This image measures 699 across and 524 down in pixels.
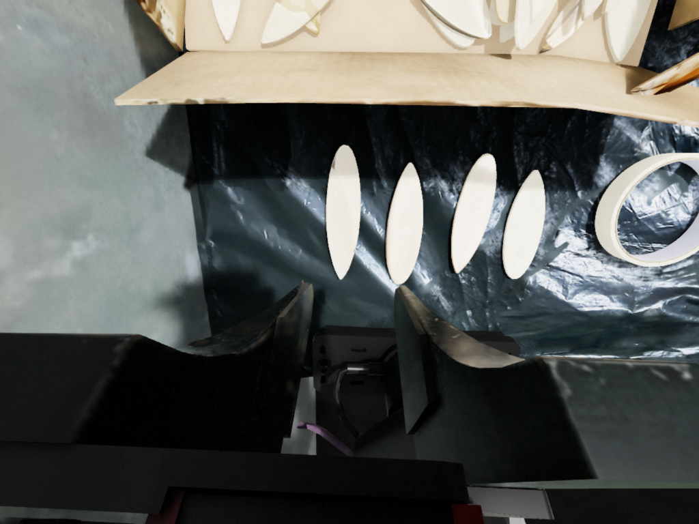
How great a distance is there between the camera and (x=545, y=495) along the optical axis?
0.219 feet

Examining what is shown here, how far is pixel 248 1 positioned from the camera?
0.684 ft

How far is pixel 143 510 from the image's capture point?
2.6cm

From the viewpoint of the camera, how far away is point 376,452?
178 millimetres

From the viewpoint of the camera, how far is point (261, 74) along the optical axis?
171mm

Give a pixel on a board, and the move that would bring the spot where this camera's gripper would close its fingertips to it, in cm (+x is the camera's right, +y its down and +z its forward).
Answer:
(482, 179), offset (11.0, -7.9, 9.9)

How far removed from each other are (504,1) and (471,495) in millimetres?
265

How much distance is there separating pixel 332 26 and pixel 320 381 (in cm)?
30.6

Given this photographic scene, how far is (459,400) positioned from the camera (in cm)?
6.3

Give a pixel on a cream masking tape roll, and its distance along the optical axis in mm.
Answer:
[676, 250], 254 mm

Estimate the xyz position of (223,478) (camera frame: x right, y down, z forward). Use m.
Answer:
(-0.012, 0.021, 0.028)

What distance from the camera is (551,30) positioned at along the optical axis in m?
0.207

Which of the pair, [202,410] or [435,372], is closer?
[202,410]

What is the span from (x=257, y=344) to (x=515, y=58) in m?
0.251

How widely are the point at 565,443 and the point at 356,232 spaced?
235mm

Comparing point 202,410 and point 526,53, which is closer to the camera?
point 202,410

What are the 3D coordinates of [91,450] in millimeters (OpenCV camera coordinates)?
(-26, 19, 29)

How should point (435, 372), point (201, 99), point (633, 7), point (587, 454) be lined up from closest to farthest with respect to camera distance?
point (587, 454), point (435, 372), point (201, 99), point (633, 7)

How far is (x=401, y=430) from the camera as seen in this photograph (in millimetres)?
177
